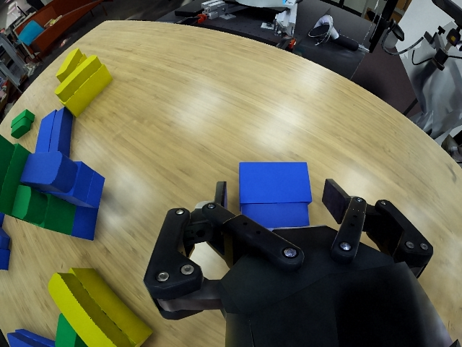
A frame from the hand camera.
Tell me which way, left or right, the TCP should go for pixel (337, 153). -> right
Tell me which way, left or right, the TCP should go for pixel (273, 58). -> right
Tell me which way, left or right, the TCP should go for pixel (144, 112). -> left
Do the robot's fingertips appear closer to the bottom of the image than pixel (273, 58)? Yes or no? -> yes
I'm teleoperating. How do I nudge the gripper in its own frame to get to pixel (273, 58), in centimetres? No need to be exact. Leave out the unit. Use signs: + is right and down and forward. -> (3, -14, 18)
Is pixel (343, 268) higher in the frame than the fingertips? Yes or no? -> no
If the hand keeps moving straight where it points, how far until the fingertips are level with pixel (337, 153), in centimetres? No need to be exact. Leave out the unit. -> 5
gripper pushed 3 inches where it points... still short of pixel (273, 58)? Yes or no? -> yes
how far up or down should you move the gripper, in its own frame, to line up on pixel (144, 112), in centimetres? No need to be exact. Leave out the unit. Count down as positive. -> -6
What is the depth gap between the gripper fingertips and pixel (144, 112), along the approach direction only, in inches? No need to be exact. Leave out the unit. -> 4
